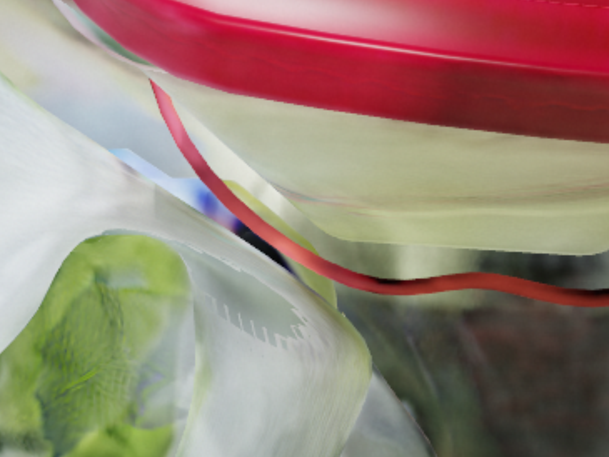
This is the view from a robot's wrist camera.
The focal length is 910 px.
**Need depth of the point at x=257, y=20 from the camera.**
About 121 mm

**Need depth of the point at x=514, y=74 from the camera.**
About 118 mm

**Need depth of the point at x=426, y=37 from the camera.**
About 119 mm

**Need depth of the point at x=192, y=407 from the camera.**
About 257 mm

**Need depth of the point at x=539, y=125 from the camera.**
About 129 mm

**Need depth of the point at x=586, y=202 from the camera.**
About 237 mm

